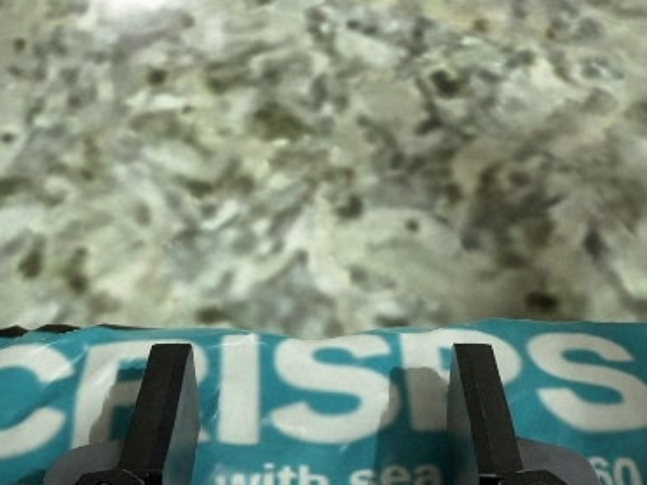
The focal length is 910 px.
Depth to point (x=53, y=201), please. ~25.2 cm
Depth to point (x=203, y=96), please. ~27.3 cm
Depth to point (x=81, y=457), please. ~14.4 cm
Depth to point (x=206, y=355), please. ~19.0 cm
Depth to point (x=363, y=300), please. ~23.5 cm
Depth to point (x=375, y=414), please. ~17.9 cm
